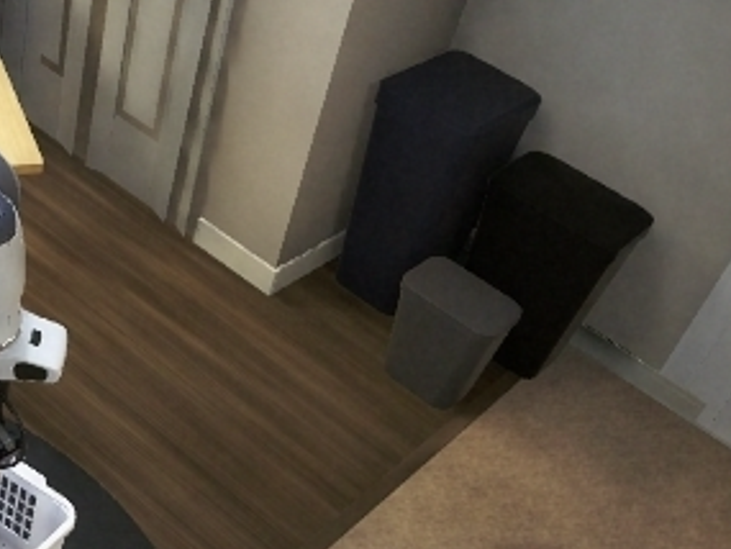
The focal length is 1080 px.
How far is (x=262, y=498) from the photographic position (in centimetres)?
244.0

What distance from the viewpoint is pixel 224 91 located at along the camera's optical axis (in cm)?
287.1

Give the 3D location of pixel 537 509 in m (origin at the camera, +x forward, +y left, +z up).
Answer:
(2.665, -0.415, -0.573)

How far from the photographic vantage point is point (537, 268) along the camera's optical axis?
286.9 cm

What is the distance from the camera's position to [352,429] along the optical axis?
2705 mm

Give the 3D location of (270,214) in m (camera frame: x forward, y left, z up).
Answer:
(2.933, 0.258, 0.160)

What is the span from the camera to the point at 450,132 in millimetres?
2718

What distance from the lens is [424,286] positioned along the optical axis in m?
2.740

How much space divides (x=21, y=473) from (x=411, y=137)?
1.762m

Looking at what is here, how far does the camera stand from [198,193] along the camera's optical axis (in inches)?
120.65

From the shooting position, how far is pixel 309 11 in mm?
2629

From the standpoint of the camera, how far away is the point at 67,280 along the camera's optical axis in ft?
9.323

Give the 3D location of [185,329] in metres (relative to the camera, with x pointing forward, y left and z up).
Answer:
(2.822, 0.473, -0.145)
